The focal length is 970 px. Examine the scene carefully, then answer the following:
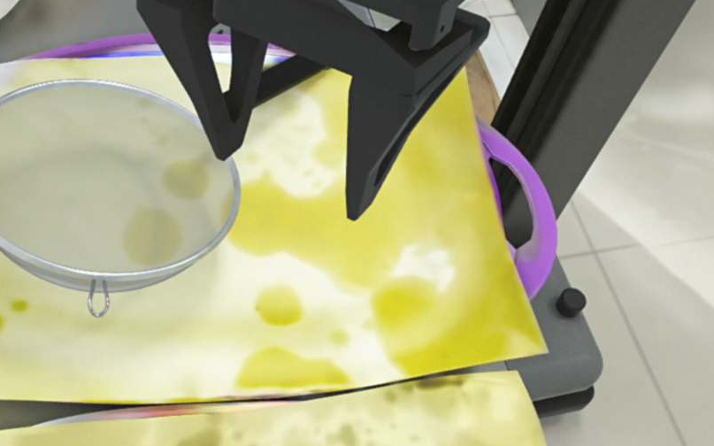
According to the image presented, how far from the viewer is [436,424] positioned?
0.675 meters

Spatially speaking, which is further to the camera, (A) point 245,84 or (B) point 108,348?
(B) point 108,348

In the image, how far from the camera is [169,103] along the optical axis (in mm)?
736

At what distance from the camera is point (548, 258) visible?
2.528 ft

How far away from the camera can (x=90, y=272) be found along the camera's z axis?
1.968ft

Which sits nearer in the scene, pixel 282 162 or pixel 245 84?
pixel 245 84

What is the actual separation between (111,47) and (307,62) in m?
0.167

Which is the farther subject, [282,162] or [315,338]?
[282,162]

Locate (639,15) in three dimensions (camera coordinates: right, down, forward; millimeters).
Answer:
(298, -219, 1047)

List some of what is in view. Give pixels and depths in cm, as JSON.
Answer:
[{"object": "purple tray", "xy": [538, 261], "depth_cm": 76.8}, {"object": "large silver mesh strainer", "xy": [88, 147], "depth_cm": 74.4}]

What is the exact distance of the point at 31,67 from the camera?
0.787m

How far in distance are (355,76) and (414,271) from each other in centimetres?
47.7

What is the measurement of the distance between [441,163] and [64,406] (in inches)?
14.06

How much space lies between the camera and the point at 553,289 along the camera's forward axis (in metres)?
1.536

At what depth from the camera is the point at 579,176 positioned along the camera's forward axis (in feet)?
4.318

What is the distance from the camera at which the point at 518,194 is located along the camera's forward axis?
1.310m

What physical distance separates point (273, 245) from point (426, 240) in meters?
0.122

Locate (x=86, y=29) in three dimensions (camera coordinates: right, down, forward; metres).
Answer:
(-0.240, -0.172, 0.852)
